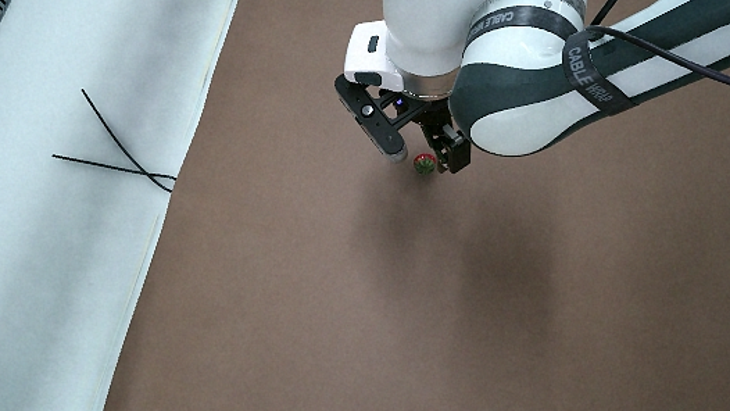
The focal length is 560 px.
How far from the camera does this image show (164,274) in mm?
803

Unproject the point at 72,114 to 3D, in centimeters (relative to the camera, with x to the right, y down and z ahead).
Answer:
(-48.4, -15.1, 92.2)

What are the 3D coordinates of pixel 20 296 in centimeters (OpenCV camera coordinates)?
(-50.6, 13.3, 81.8)

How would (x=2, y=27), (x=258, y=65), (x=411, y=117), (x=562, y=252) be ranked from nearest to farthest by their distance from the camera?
(x=411, y=117) < (x=562, y=252) < (x=258, y=65) < (x=2, y=27)

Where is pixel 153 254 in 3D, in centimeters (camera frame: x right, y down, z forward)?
(-30.8, 7.2, 81.4)

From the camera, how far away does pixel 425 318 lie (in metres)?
0.760

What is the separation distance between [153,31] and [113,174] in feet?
0.896

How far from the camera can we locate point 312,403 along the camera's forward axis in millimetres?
731

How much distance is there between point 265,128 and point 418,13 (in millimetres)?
456

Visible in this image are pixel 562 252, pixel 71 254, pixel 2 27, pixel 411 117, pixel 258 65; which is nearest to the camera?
pixel 411 117

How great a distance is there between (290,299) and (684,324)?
1.706 feet

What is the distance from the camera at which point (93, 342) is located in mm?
788

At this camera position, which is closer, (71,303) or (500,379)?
(500,379)

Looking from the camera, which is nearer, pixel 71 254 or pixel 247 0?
pixel 71 254

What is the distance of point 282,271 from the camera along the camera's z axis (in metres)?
0.795

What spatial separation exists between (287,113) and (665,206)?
56.9cm

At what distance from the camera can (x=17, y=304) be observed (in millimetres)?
813

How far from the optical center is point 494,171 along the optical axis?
2.720 feet

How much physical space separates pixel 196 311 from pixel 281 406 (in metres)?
0.176

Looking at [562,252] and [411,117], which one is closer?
[411,117]

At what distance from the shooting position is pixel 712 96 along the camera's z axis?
33.48 inches

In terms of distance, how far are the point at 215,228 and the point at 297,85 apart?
0.264 meters

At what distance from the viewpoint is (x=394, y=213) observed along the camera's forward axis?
816 millimetres
